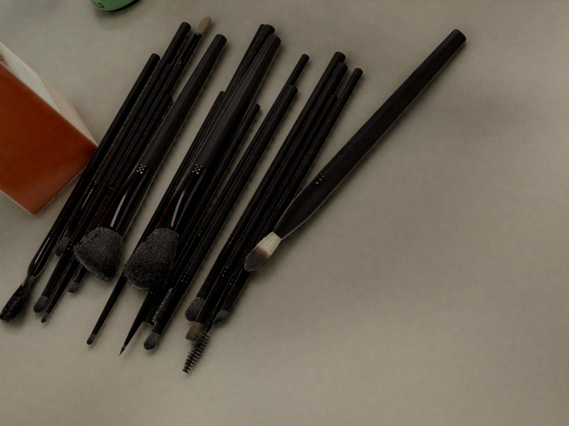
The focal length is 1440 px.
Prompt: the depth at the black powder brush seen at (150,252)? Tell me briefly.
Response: About 33 inches from the camera.

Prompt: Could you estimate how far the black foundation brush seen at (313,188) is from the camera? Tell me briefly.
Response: It's about 31 inches away.

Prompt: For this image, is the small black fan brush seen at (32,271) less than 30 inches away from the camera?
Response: No.

